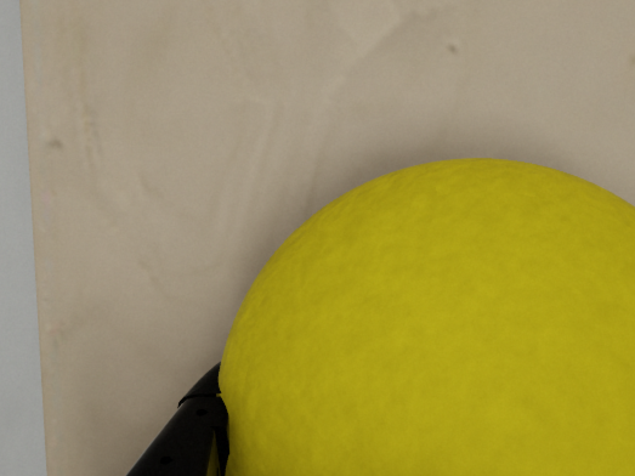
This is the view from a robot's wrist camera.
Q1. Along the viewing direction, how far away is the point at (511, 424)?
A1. 9.3 cm

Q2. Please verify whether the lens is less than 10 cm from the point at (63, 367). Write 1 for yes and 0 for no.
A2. 0

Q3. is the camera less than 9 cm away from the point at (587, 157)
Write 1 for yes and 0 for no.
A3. 0

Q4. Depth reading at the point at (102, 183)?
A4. 16.2 cm

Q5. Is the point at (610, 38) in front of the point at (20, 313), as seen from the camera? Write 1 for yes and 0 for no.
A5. 1

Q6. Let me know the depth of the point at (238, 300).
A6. 15.8 cm

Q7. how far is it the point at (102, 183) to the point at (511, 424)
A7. 10.2 cm

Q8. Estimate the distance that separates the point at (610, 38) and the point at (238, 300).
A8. 8.8 cm

